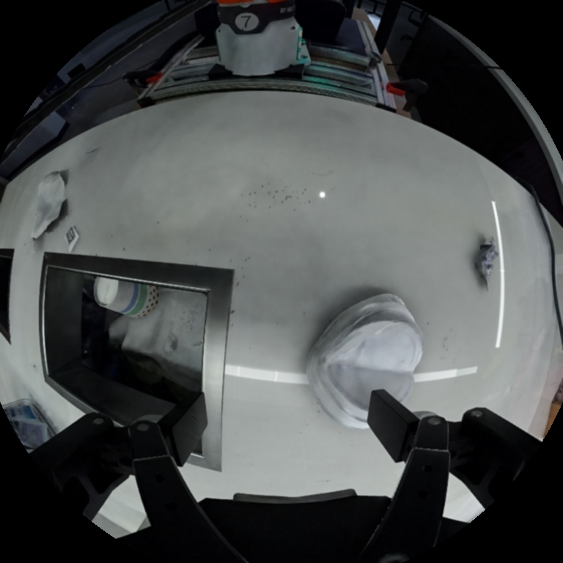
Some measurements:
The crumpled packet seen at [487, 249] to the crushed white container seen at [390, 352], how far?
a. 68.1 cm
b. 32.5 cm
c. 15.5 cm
c.
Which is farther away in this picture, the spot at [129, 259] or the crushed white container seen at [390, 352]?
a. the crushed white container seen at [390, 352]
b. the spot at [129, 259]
b.
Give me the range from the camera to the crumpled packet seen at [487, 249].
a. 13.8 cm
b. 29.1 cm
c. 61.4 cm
a.
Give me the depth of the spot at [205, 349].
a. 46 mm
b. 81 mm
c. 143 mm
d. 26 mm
c.
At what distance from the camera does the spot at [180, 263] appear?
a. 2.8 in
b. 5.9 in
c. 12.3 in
b.
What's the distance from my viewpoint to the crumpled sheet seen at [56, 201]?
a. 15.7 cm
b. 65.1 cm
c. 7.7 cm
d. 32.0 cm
a.
